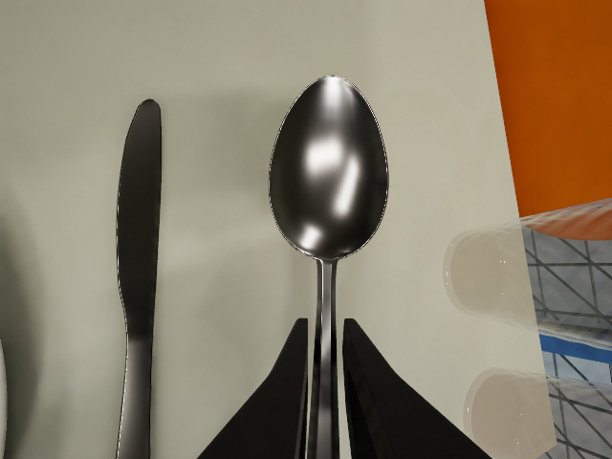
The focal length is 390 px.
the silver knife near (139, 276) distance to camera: 161 mm
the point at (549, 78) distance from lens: 610 mm
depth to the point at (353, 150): 128 mm
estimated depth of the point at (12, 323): 143 mm
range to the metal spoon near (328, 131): 127 mm
